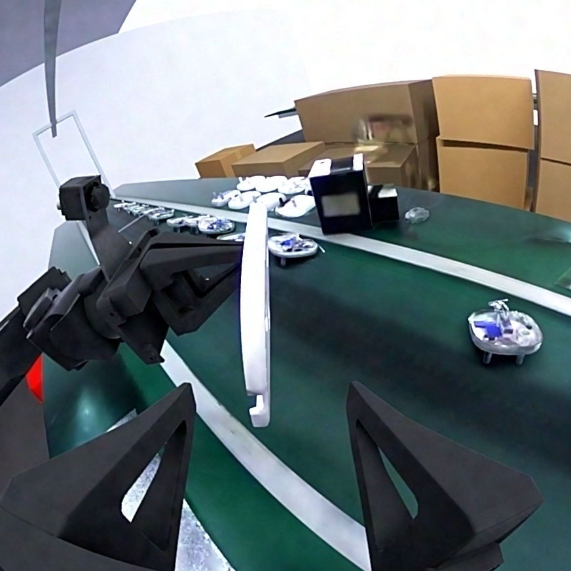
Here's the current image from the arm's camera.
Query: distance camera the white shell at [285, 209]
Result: Approximately 31.8 in.
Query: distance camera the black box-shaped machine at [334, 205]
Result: Approximately 23.6 in.
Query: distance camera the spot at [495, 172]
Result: Approximately 46.0 in.
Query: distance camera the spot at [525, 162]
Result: Approximately 39.6 in.
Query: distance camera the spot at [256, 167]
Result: Approximately 69.9 in.
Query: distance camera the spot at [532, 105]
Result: Approximately 31.7 in.
